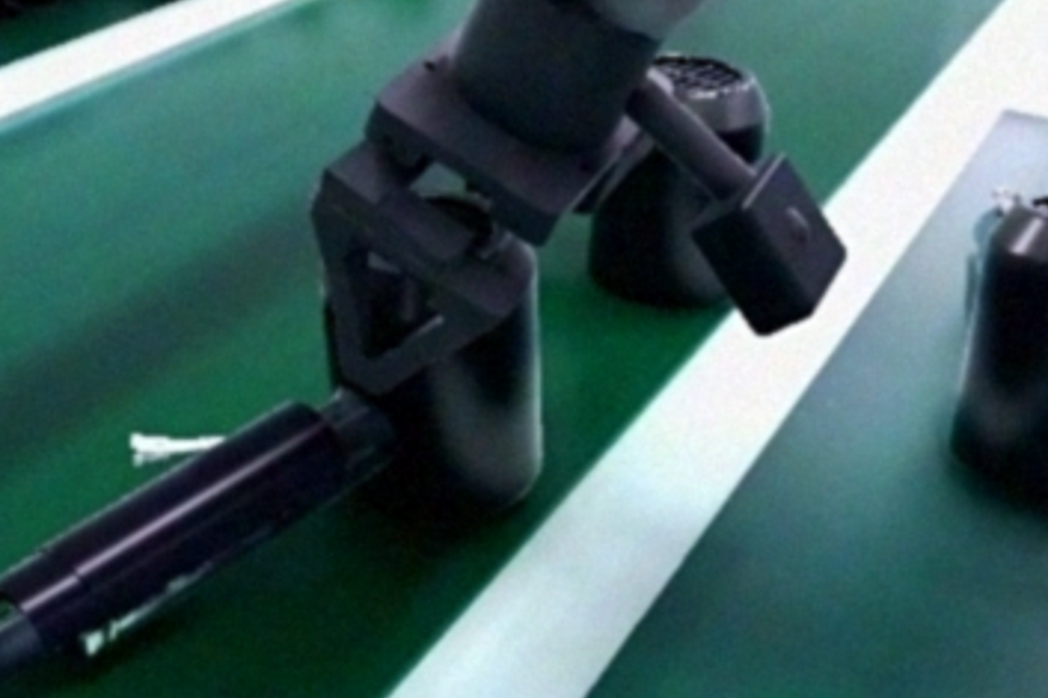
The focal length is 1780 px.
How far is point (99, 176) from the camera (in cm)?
89.5
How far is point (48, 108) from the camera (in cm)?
97.7
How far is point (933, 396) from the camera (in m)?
0.74
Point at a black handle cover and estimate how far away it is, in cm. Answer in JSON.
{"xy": [250, 458], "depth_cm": 56.6}
